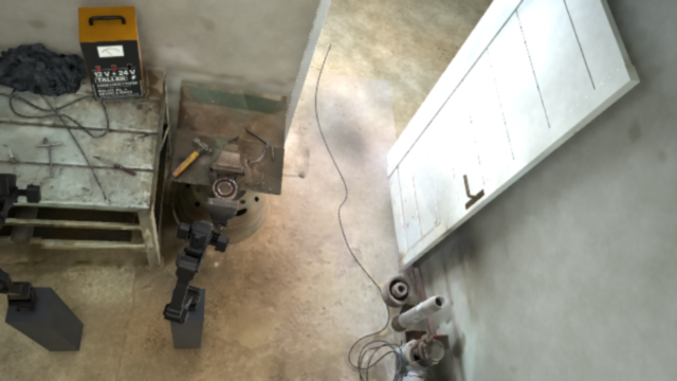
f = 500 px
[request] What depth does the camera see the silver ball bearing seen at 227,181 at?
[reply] about 2.16 meters
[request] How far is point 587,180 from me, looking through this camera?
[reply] about 1.89 meters
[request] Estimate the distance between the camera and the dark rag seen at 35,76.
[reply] about 2.28 meters
